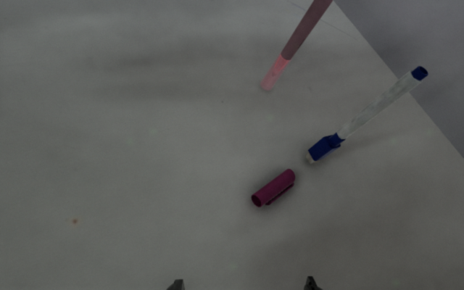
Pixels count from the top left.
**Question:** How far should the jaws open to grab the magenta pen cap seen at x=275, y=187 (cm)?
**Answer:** About 1.4 cm

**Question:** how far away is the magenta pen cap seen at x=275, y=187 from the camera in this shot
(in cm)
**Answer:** About 20.4 cm

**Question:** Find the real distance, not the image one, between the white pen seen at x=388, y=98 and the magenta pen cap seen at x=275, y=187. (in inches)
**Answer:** About 3.8 in

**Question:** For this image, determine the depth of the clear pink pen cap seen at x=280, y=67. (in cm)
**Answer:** About 24.7 cm

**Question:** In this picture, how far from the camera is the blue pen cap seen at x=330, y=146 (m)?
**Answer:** About 0.218 m

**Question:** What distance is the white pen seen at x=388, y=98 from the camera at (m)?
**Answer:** About 0.173 m

